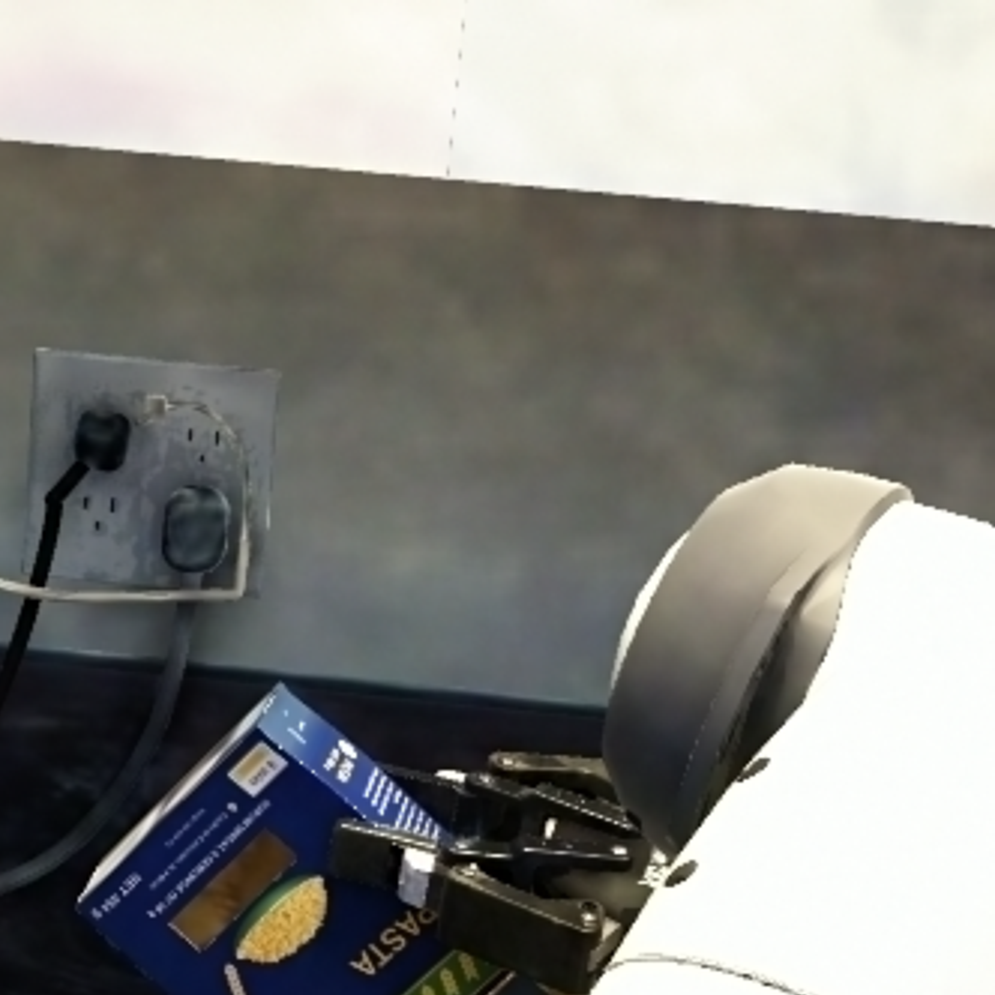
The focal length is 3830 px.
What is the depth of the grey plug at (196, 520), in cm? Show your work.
Physical size ≈ 4.1 cm
Edge pixels: (196, 485), (196, 572)
Size in pixels = 572 − 485 = 87 px
Distance from the camera = focal length × physical size ÷ size in pixels = 3830 × 4.1 ÷ 87 = 180.5 cm
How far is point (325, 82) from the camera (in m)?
1.40
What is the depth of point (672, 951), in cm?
76.1
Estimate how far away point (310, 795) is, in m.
1.37
